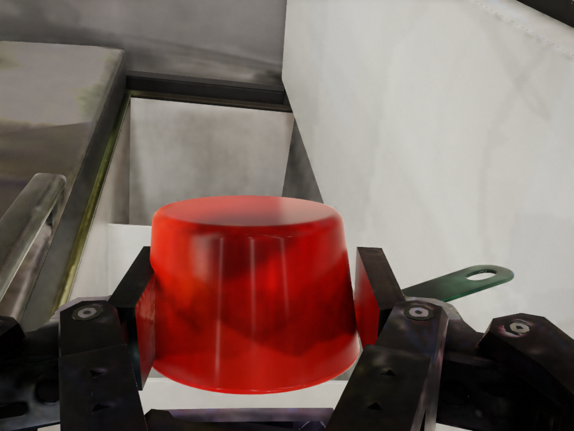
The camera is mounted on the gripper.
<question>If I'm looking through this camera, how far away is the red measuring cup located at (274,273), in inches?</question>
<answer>About 5.3 in</answer>
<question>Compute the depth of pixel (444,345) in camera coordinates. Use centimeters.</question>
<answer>About 11.7 cm</answer>
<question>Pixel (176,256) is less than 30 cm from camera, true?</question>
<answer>Yes</answer>
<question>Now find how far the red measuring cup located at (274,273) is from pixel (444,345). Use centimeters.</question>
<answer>About 4.1 cm</answer>
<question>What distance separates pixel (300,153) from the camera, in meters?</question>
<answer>About 1.217 m</answer>
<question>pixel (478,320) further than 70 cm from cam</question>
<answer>No</answer>
